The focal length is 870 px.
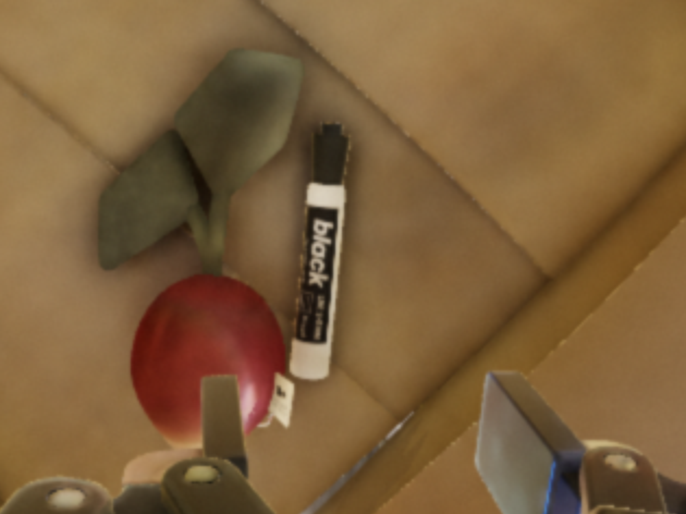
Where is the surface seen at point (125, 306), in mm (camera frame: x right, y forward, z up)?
(-106, 415, -23)

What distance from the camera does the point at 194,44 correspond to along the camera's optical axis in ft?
1.302

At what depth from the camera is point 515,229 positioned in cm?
42.7

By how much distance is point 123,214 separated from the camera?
1.264ft

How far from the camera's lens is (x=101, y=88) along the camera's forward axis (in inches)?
15.59

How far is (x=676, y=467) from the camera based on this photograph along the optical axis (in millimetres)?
252

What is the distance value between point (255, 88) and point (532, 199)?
0.148 metres

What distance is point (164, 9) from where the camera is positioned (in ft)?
1.286

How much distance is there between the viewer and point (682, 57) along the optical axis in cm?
41.7

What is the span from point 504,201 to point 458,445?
128 millimetres

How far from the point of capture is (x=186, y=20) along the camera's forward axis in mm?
394

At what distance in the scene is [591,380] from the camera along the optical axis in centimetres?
32.1

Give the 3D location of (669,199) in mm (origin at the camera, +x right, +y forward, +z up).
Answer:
(156, 398, 31)

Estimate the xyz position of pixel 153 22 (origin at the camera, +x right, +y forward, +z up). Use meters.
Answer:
(-0.085, 0.393, 0.111)

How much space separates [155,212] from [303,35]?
4.23 inches
